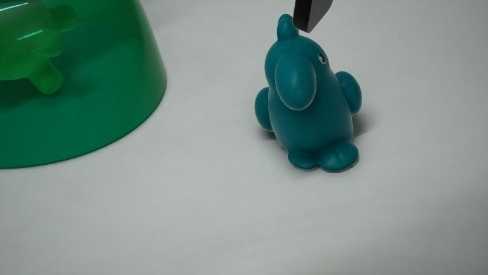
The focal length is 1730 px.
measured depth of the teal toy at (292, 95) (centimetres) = 81.9
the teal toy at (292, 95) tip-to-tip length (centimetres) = 6.7
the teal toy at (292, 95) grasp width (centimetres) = 4.3
